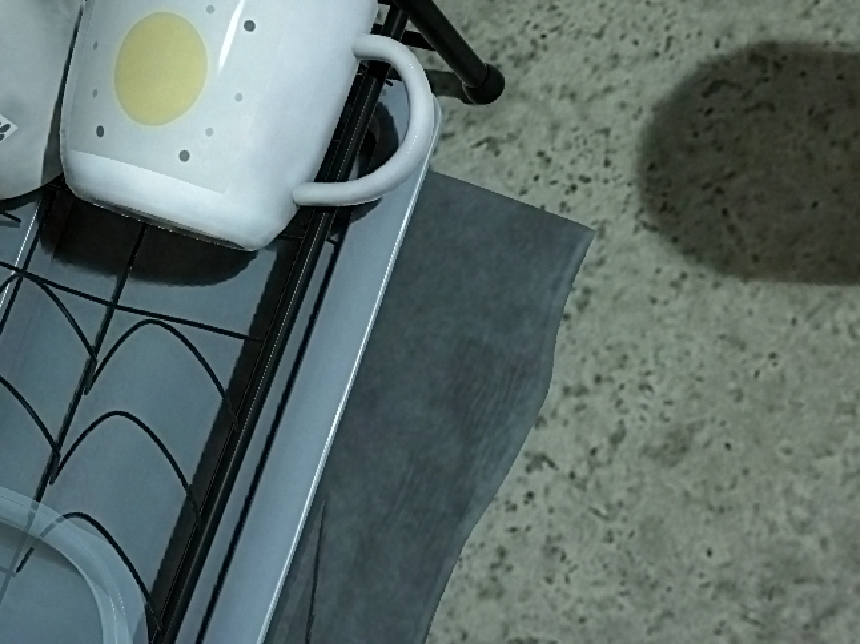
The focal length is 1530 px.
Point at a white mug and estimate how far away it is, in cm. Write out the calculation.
Pixel: (187, 127)
Edges: (74, 42), (429, 144)
Apparent size = √((429 - 74)² + (144 - 42)²) = 369 px
True size ≈ 12.9 cm
Depth = focal length × true size / apparent size = 1530 × 12.9 / 369 = 53.5 cm
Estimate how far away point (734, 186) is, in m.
0.571
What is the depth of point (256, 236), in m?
0.540
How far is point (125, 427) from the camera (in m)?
0.629
